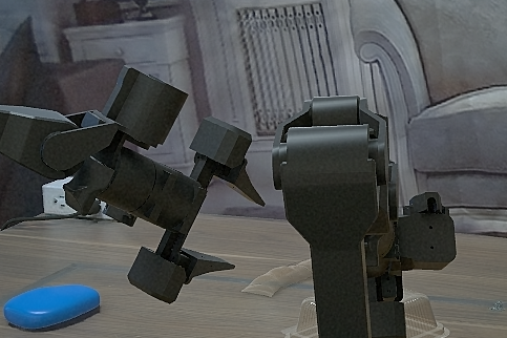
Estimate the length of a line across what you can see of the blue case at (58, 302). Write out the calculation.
True size ≈ 11.8 cm
Opposite edges: (4, 316), (98, 293)
Size in the image = √((98 − 4)² + (316 − 293)²) = 97 px
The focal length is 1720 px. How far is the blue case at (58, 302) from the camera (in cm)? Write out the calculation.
Distance = focal length × true size / size in the image = 1720 × 11.8 / 97 = 209.2 cm
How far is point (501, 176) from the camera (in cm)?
231.3
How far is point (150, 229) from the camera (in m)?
2.494
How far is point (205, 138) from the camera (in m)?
1.717
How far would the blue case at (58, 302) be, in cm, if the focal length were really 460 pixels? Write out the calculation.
Distance = focal length × true size / size in the image = 460 × 11.8 / 97 = 56.0 cm
